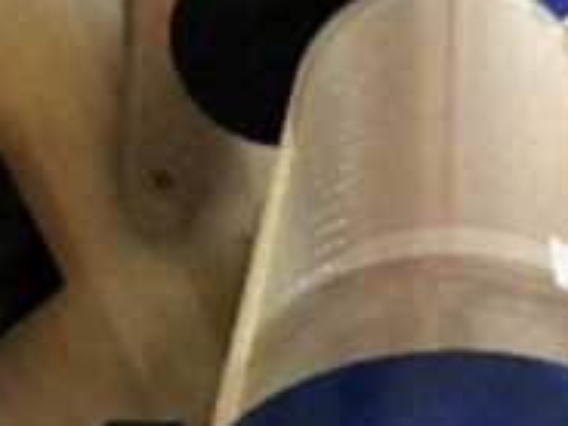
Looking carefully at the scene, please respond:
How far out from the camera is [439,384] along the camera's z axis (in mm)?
87

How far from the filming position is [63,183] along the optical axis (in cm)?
41.2

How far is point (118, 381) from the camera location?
1.496 ft

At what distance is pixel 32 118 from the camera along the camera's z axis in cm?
40.0

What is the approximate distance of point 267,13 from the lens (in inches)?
10.22

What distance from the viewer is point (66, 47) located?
15.17 inches

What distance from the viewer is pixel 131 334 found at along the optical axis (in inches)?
17.47
